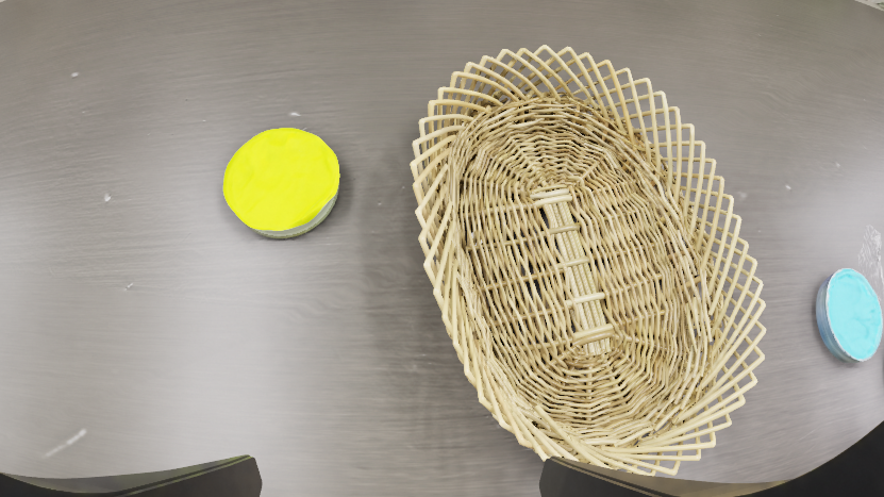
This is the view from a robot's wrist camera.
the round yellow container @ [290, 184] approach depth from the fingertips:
27.7 cm.
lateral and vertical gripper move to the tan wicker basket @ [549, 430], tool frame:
9.0 cm to the right and 12.9 cm down.
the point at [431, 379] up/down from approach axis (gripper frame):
12.8 cm down.
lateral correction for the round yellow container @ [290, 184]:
Left.
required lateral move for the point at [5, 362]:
Left.
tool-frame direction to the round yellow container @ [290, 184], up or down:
Down.
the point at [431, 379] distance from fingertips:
22.7 cm.
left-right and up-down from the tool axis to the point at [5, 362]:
34.7 cm to the left and 13.4 cm down.
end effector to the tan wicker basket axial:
13.5 cm.
